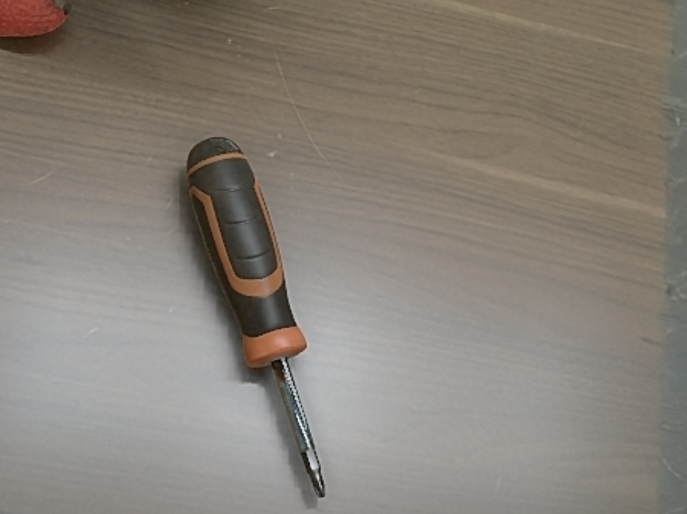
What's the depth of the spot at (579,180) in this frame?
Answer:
67.2 centimetres
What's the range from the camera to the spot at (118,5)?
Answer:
63.2 centimetres
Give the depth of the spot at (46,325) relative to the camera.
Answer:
55.7 centimetres
